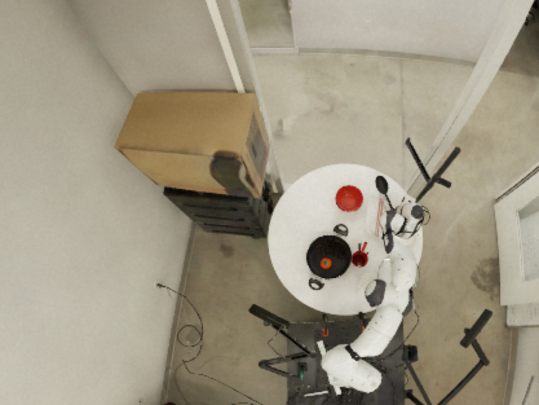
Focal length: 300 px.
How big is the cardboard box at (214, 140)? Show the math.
Real span ~ 77.5 cm
Edges: (121, 130), (270, 147)
Apparent span = sqrt((270 - 121)**2 + (147 - 130)**2) = 150 px
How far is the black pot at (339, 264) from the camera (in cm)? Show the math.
Real span ~ 25.1 cm
Edges: (306, 259), (351, 254)
Apparent span = sqrt((351 - 306)**2 + (259 - 254)**2) = 45 px
Distance = focal length * real span / apparent span = 300 * 25.1 / 45 = 167.3 cm
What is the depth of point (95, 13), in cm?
104.8
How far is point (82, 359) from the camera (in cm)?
109.9
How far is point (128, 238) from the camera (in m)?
1.60
